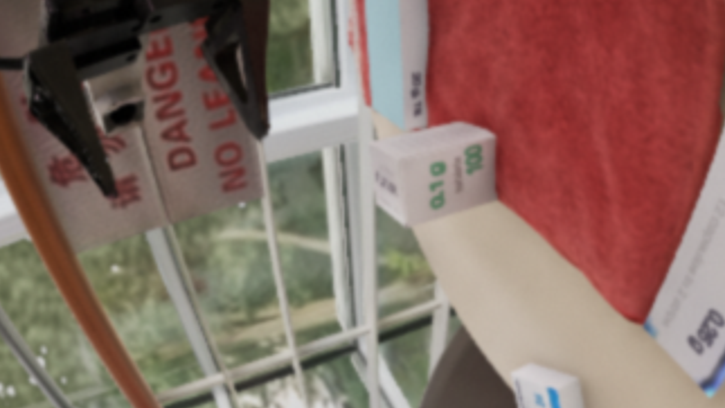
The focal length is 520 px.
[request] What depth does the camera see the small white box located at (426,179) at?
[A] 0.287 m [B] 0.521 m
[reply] [A] 0.287 m
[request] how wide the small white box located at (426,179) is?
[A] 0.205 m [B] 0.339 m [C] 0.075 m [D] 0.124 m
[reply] [C] 0.075 m
